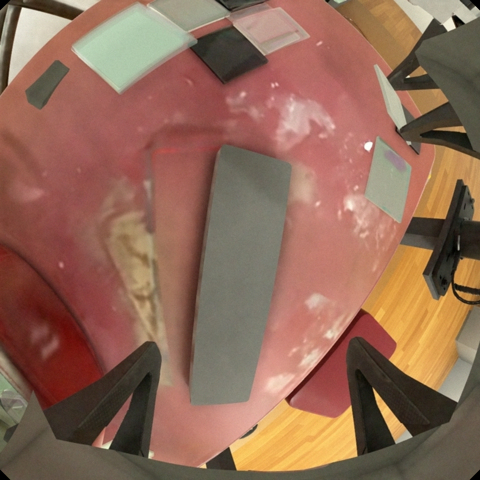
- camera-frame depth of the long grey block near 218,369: 0.159 m
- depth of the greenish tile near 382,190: 0.203 m
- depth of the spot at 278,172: 0.152 m
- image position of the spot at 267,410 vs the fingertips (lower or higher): lower
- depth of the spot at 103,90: 0.131 m
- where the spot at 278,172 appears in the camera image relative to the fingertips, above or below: above
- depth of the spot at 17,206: 0.122 m
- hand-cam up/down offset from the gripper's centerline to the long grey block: 0.072 m down
